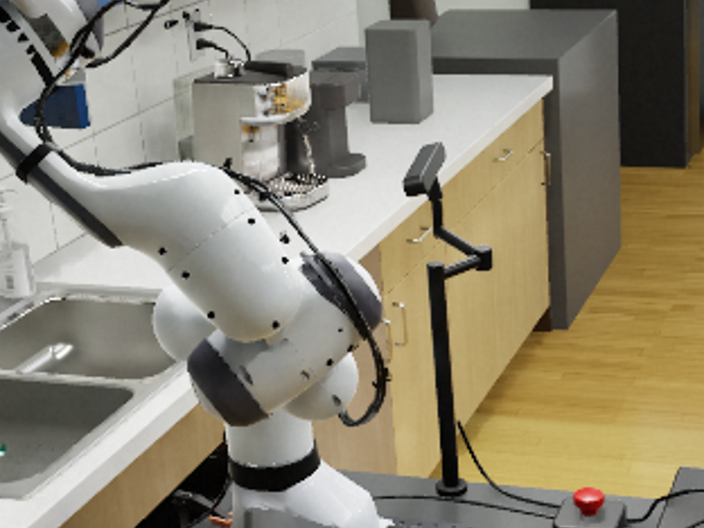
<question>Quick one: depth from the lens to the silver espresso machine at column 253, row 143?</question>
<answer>roughly 3.42 m</answer>
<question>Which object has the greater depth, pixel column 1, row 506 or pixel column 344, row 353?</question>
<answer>pixel column 1, row 506</answer>
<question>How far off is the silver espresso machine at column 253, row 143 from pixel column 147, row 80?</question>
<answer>roughly 0.34 m</answer>
